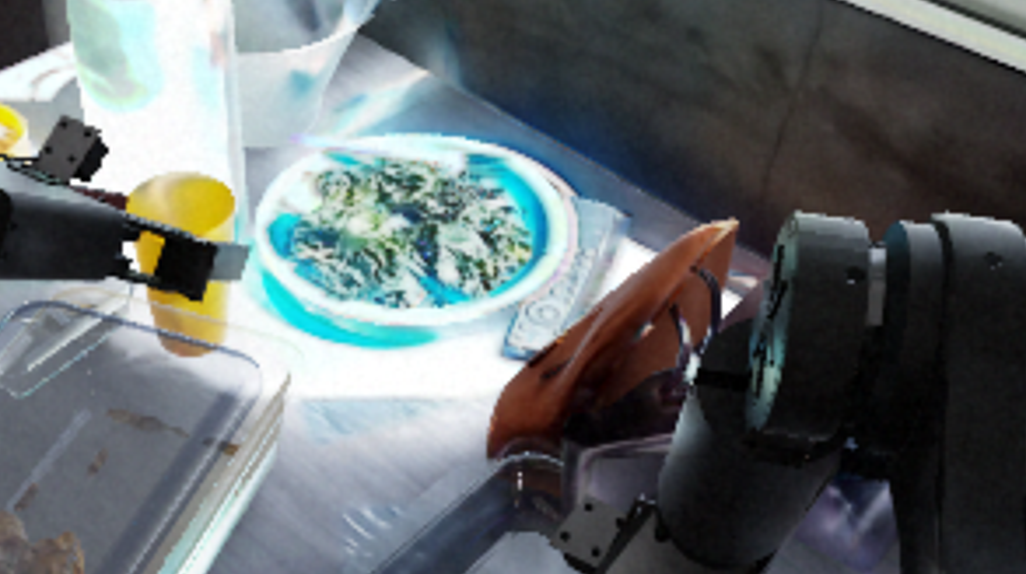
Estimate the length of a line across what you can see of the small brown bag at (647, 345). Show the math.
True size ≈ 18.0 cm
Opposite edges: (518, 454), (728, 278)
Size in pixels = √((728 − 518)² + (454 − 278)²) = 274 px
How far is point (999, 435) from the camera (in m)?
0.343
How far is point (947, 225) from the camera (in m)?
0.370
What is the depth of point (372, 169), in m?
1.204
